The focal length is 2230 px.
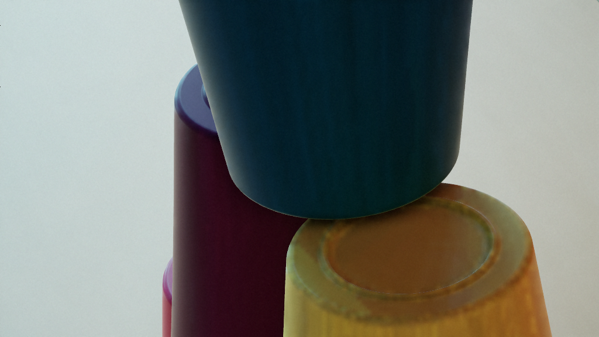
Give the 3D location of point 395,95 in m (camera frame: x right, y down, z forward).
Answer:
(0.021, -0.016, 0.484)

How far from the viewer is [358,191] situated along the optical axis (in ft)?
1.63

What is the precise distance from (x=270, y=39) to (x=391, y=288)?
0.06 m

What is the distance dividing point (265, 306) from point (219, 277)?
14 mm

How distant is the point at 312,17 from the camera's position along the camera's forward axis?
0.47m

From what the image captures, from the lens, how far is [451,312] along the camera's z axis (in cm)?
47.3

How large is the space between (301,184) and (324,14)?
0.05 m

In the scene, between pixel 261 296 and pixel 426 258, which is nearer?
pixel 426 258

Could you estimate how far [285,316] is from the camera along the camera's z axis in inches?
19.69

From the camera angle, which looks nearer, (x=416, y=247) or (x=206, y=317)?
(x=416, y=247)

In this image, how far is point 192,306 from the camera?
0.57 m

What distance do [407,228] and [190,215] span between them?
0.256 feet

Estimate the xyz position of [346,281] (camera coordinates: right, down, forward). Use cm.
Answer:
(1.0, 2.4, 48.4)

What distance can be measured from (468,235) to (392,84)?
40 millimetres

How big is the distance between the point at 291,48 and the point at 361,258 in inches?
2.04

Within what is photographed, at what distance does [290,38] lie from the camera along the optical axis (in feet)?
1.54

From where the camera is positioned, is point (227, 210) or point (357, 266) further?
point (227, 210)

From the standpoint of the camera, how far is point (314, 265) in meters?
0.49

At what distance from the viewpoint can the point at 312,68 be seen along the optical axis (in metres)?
0.47

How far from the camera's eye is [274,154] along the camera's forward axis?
1.625 feet

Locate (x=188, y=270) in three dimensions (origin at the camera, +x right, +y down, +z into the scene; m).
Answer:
(-0.028, 0.026, 0.568)
